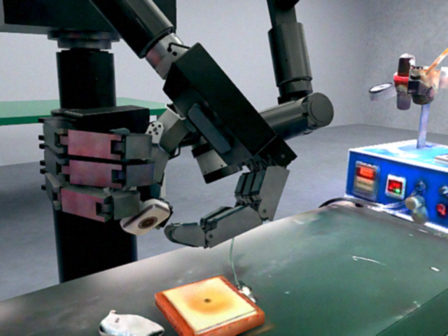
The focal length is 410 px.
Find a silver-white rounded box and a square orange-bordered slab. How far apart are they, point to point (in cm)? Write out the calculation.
Silver-white rounded box: at (149, 219), depth ≈ 47.3 cm
Square orange-bordered slab: at (217, 316), depth ≈ 46.0 cm
Difference across the image ≈ 13.1 cm
Depth difference = 47.3 − 46.0 = 1.3 cm
Straight-line distance = √(difference across the image² + depth difference²) = √(13.1² + 1.3²) = 13.2 cm
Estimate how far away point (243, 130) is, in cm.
40.3
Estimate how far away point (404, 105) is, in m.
0.917
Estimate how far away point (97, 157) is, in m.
0.436
